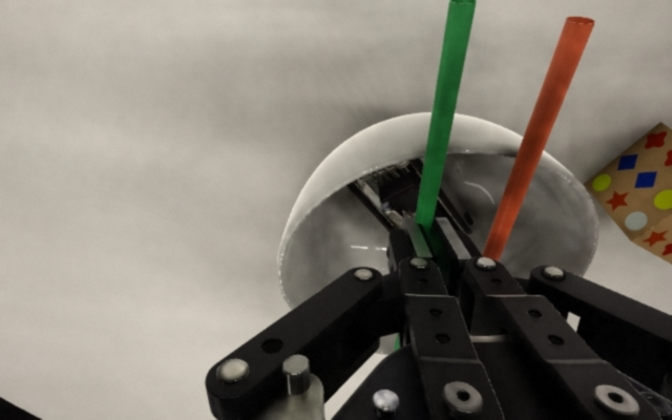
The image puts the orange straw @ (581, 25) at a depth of 106 mm.
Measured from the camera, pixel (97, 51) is 196 mm away.
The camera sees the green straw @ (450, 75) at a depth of 115 mm.
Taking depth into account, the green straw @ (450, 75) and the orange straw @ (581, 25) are 36 mm apart.
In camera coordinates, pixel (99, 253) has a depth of 296 mm.
